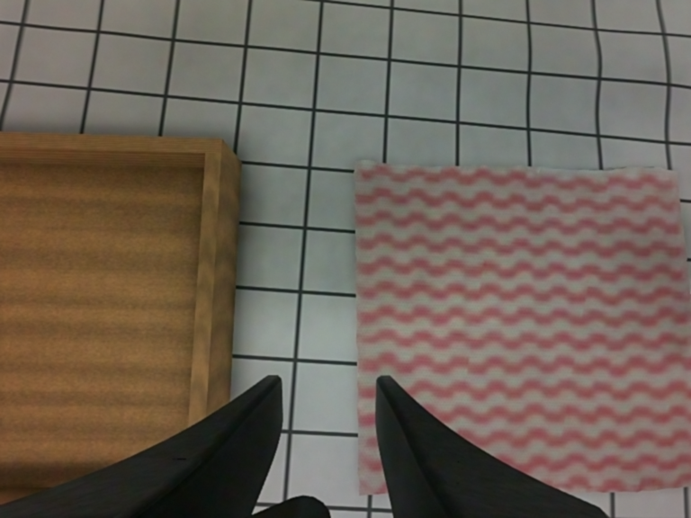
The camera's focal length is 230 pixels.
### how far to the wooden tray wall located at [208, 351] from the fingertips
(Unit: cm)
6.3 centimeters

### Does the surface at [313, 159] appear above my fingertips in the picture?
Yes

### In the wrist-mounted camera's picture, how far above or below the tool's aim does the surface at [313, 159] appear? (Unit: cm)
Up by 11.8 centimeters

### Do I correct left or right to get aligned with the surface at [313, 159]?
Left

